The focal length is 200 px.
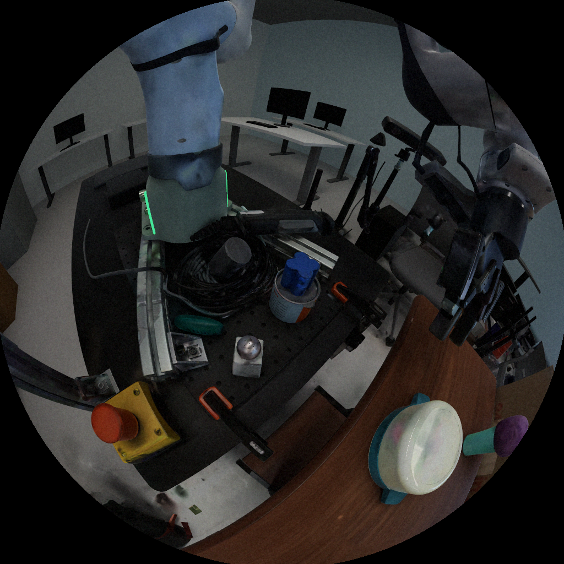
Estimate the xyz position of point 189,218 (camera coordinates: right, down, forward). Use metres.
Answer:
(-0.139, -0.096, 0.265)

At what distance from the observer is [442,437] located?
0.12 meters

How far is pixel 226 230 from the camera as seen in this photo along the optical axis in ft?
0.97

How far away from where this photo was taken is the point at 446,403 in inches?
5.70

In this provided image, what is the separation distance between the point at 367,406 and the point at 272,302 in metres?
0.19

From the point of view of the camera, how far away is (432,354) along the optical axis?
254 millimetres

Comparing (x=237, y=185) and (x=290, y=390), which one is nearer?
(x=290, y=390)

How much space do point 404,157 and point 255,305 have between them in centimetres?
43.1

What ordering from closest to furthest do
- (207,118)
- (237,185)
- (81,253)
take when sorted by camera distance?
1. (207,118)
2. (81,253)
3. (237,185)

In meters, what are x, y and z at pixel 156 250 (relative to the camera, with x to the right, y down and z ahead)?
(-0.202, -0.050, 0.272)

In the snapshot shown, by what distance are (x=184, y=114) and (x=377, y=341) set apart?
4.453 ft

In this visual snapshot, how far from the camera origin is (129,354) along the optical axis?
8.38 inches

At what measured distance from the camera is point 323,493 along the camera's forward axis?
4.70 inches

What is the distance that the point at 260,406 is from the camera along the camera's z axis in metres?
0.22

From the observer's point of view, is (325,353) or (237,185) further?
(237,185)

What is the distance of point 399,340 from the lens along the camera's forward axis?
269 mm

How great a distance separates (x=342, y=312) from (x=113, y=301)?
407 millimetres
